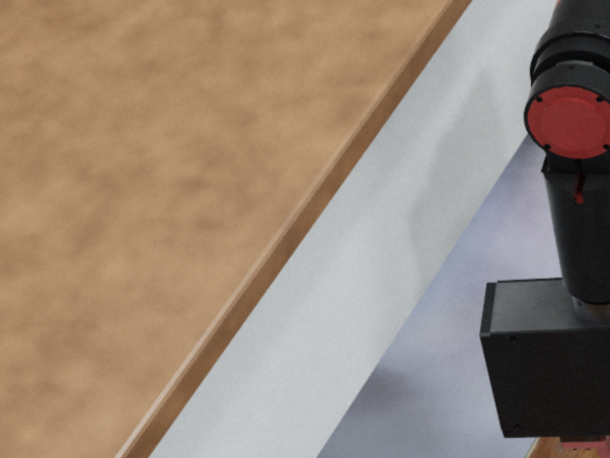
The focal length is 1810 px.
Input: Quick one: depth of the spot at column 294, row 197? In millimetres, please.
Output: Around 900 mm
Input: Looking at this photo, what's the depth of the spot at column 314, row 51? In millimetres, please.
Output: Around 966 mm
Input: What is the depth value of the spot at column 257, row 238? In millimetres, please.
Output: Around 887 mm
